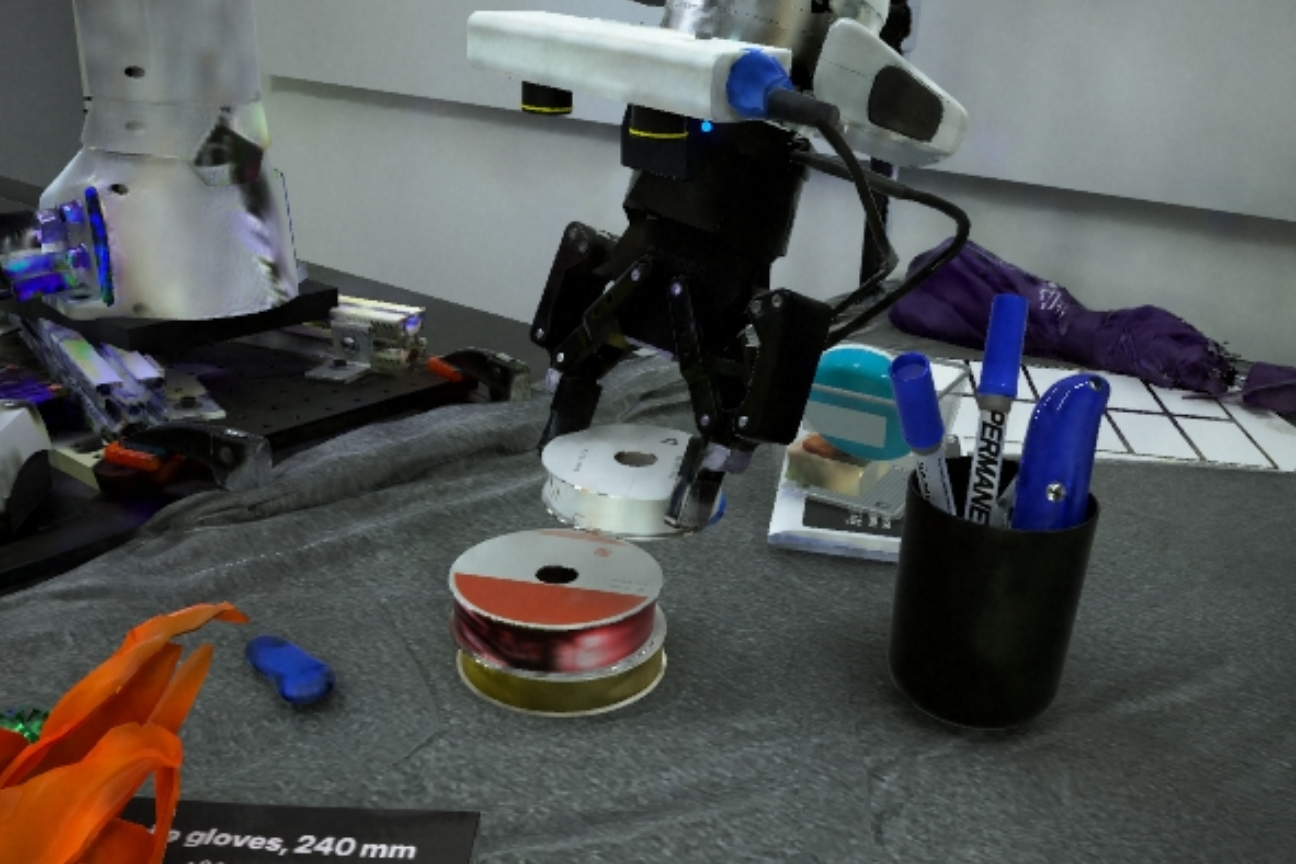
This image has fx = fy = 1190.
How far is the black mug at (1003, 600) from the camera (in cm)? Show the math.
Physical size ≈ 7.8 cm
Endpoints: (897, 575), (1076, 617)
Apparent size = √((1076 − 897)² + (617 − 575)²) = 184 px
Distance = focal length × physical size ÷ apparent size = 1190 × 7.8 ÷ 184 = 50.4 cm
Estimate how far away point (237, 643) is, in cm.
56.4
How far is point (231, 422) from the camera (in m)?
0.795
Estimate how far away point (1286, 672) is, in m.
0.597
